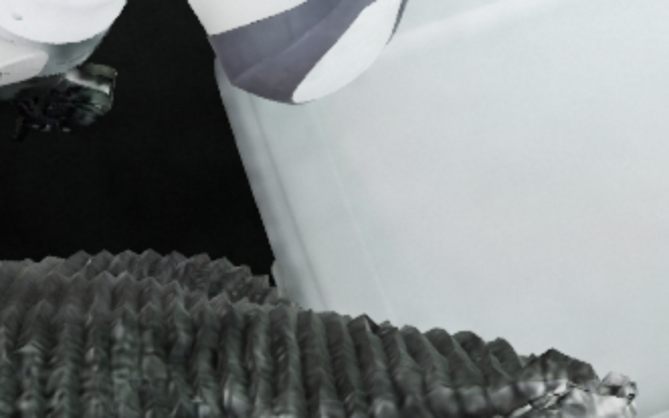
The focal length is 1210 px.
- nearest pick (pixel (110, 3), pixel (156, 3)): pixel (110, 3)
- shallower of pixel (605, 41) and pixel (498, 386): pixel (498, 386)
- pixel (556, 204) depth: 83.9 centimetres
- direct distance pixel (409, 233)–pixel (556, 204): 10.9 centimetres
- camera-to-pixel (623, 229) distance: 83.9 centimetres
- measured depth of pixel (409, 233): 81.5 centimetres
